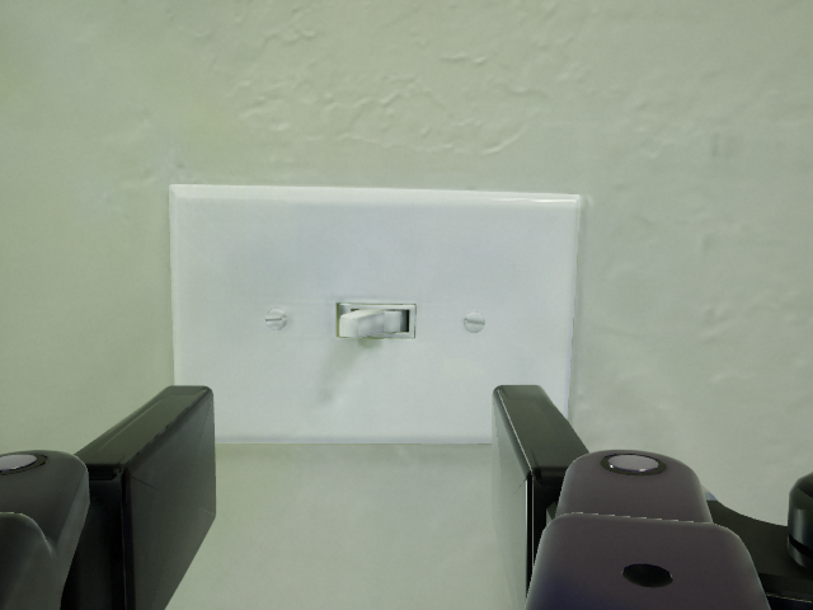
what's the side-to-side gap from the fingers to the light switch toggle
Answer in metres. Right: 0.002 m
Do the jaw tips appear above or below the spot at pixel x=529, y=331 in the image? Below
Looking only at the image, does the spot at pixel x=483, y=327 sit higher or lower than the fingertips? Higher
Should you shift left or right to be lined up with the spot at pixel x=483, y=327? Right
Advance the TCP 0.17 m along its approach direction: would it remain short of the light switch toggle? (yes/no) No
